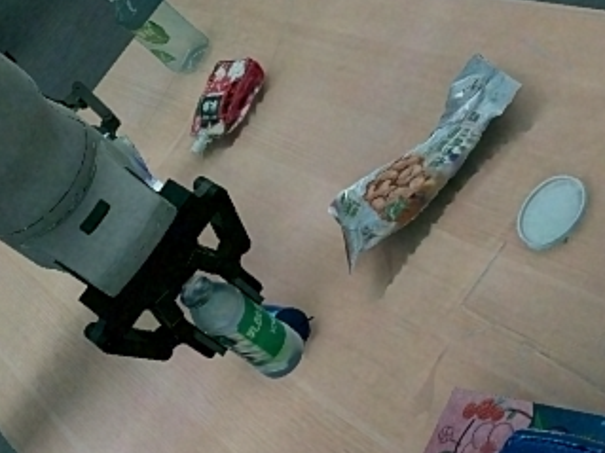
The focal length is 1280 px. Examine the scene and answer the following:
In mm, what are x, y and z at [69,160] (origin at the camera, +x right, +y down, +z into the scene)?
(-134, -38, 743)

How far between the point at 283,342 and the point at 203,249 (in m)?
0.107

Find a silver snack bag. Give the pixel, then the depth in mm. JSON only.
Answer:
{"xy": [439, 158], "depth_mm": 1195}

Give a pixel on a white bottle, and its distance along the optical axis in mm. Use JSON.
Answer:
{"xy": [279, 342], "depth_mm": 940}

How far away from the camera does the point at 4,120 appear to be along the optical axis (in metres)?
0.703

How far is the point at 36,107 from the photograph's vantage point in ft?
2.379

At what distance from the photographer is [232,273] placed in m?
0.891

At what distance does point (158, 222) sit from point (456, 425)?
0.329 m

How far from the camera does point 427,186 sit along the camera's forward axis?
1.193m

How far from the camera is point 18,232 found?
0.751m

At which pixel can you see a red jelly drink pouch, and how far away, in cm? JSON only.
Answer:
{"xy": [224, 97], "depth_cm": 157.1}

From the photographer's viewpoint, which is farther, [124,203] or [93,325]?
[93,325]

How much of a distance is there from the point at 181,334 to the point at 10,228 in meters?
0.176

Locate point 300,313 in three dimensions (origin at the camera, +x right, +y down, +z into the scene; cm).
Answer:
(-0.2, 8.3, 122.6)

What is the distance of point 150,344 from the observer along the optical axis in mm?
870

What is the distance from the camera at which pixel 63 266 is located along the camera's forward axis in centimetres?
74.6

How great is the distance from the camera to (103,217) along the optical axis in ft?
2.436

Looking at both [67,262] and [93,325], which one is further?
[93,325]

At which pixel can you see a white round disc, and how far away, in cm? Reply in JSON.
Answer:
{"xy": [547, 207], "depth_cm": 110.0}

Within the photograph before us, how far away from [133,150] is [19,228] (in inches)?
17.51
